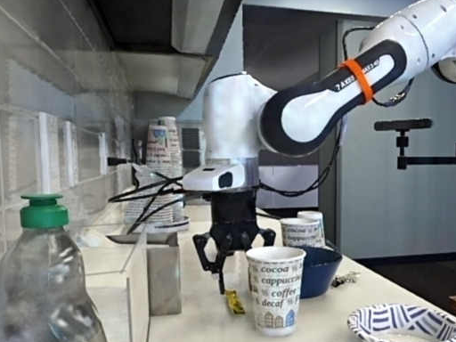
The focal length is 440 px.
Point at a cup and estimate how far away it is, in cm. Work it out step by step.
Pixel: (272, 275)
Edges: (275, 246), (275, 335)
Apparent size = 335 - 246 = 89 px
Real size ~ 13.4 cm
Depth = focal length * real size / apparent size = 440 * 13.4 / 89 = 66.2 cm
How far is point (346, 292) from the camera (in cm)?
82.4
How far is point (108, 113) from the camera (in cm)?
130.9
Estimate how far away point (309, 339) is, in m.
0.612
